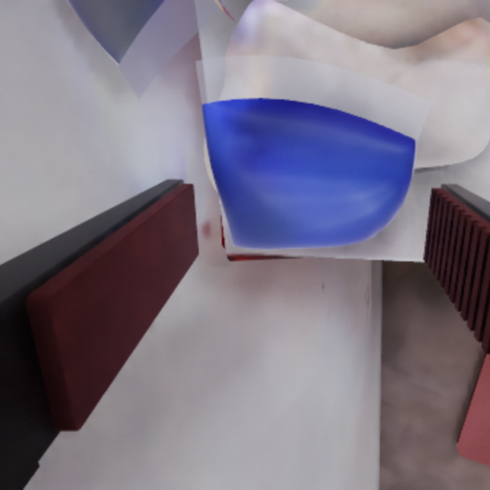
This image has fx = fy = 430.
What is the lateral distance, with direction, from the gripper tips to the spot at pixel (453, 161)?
1.7 inches to the right
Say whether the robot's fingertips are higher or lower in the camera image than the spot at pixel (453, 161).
Lower
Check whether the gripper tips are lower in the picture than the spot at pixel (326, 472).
No
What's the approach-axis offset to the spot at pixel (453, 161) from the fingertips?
Approximately 0.4 inches
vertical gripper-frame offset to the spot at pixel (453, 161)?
0.6 inches up
